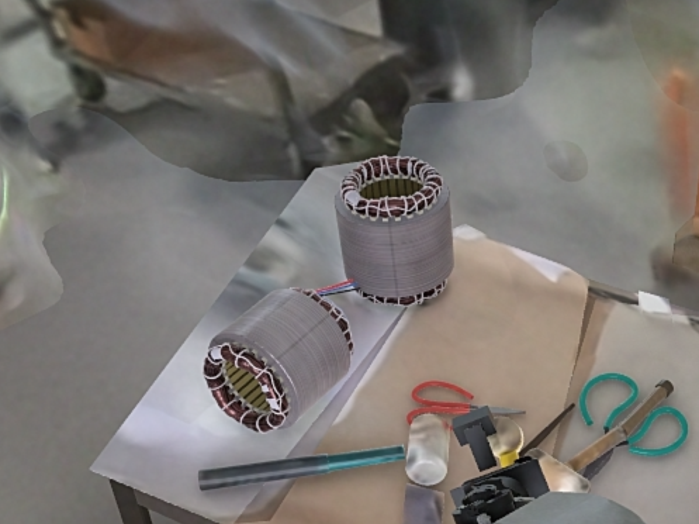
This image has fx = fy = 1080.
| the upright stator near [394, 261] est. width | 0.16 m |
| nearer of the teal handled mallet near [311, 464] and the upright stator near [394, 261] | the teal handled mallet |
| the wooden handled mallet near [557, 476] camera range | 1.27 m |
